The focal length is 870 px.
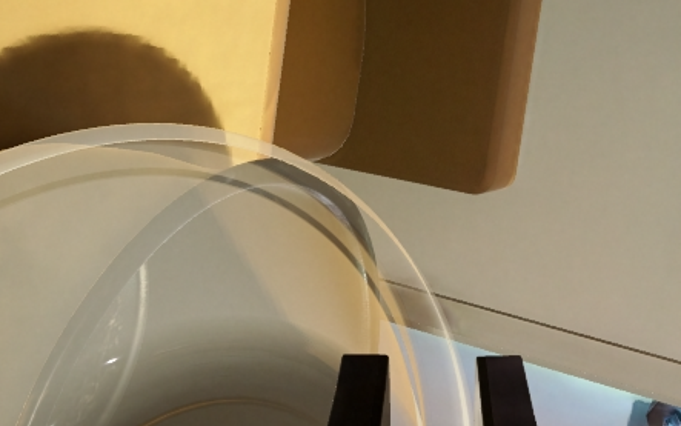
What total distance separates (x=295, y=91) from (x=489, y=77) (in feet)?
0.886

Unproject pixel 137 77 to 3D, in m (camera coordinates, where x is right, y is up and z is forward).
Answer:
(-0.111, 0.075, 0.488)

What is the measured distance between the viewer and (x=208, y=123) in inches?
21.56

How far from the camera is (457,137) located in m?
1.218

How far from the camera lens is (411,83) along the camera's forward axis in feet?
4.091

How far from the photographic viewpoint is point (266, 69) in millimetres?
586

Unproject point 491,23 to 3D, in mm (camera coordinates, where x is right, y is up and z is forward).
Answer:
(208, 262, 1174)

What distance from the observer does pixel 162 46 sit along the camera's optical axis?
498mm

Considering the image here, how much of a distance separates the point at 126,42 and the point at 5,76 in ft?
0.251

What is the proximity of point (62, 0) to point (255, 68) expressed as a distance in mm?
164

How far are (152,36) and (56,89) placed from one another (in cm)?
7.0

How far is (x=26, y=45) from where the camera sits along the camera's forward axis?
42.3 cm

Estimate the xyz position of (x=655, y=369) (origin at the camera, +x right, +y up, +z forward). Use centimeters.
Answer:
(45.5, -22.7, 122.8)

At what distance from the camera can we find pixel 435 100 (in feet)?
4.034

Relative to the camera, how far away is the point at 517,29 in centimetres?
116.9

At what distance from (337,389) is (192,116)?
1.421ft

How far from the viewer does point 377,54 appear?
1.271m
